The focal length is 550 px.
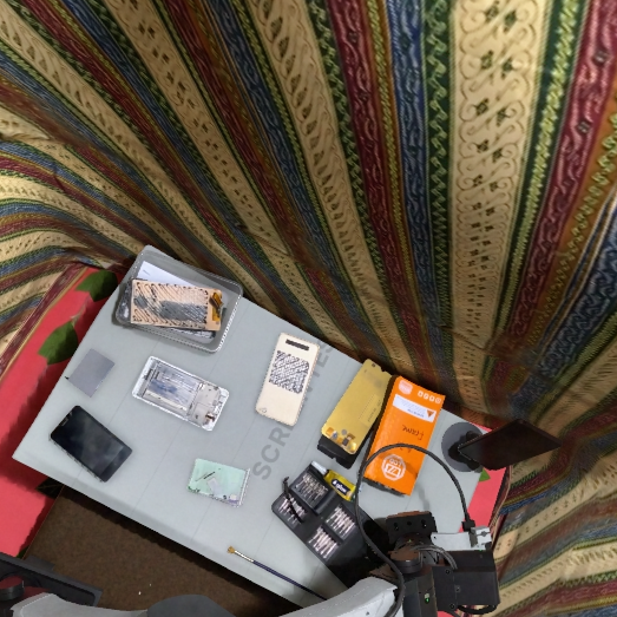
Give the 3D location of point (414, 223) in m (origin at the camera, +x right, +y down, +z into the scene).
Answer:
(0.082, -0.066, 0.431)

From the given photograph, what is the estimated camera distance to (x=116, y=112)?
49.6 centimetres

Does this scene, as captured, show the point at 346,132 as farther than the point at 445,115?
Yes

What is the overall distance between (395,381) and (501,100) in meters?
0.64

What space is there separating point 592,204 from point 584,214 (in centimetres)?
1.0

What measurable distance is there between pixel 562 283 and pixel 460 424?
0.54 metres

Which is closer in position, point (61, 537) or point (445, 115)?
point (445, 115)

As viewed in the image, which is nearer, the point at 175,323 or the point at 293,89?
the point at 293,89

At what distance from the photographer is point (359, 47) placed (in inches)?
12.00

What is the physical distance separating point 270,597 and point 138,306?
537 mm

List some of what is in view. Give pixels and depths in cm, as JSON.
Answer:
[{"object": "black phone", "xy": [86, 440], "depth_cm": 79.0}, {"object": "gold phone back cover", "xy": [293, 379], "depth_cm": 88.4}, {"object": "clear plastic tub", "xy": [211, 282], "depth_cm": 86.5}]

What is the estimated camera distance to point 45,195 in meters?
0.72

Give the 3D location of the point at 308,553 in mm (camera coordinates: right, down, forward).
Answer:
(0, 380, 849)

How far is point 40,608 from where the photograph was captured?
2.010 feet

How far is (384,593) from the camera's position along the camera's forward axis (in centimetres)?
57.3

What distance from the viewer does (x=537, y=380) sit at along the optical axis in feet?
2.22

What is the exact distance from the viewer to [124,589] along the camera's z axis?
871mm

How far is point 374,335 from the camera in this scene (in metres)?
0.80
